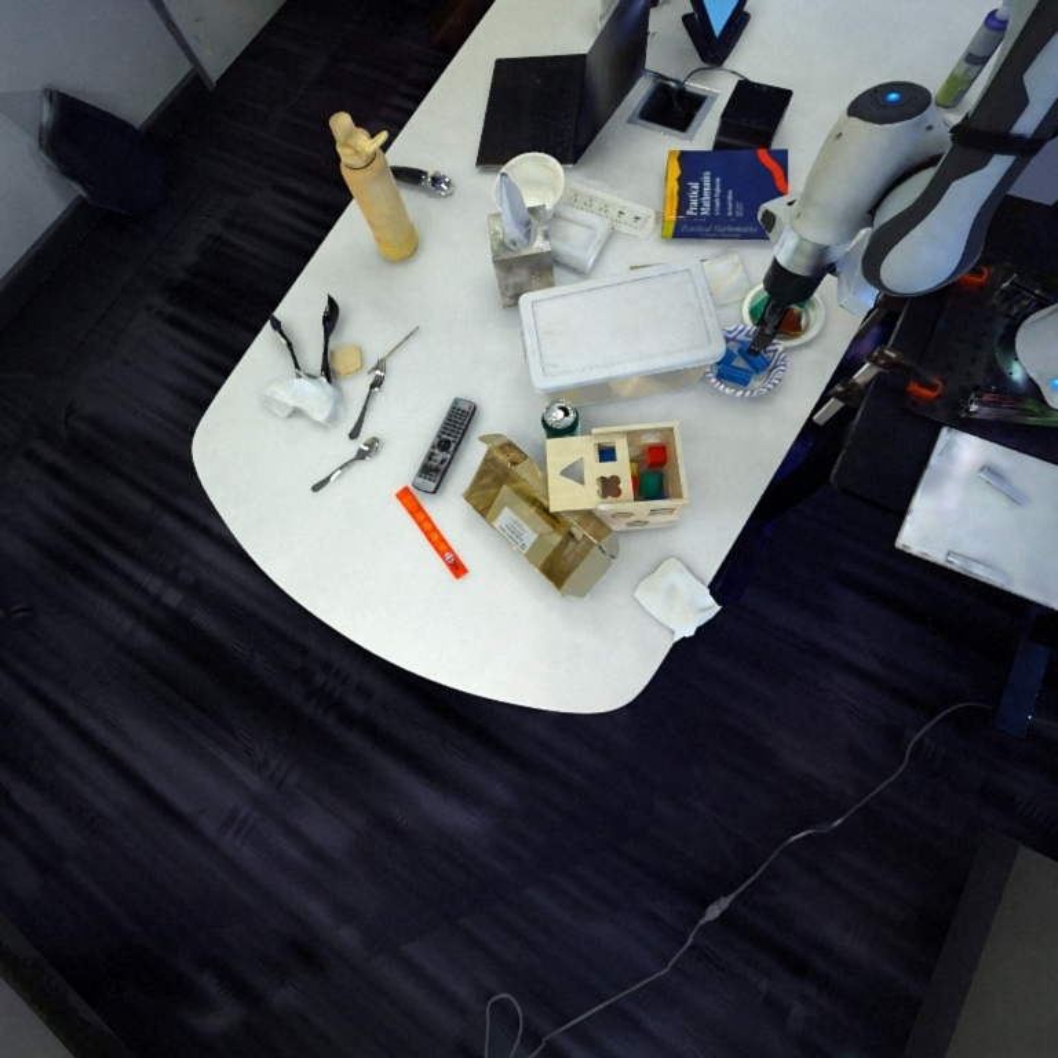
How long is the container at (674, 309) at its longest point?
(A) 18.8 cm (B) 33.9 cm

(B) 33.9 cm

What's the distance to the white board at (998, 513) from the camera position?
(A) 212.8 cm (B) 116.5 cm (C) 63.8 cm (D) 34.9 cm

(C) 63.8 cm

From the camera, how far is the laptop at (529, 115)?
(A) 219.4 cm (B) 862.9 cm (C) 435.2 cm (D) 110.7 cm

(D) 110.7 cm

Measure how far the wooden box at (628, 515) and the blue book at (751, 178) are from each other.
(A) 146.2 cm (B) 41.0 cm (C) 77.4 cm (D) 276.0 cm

(C) 77.4 cm

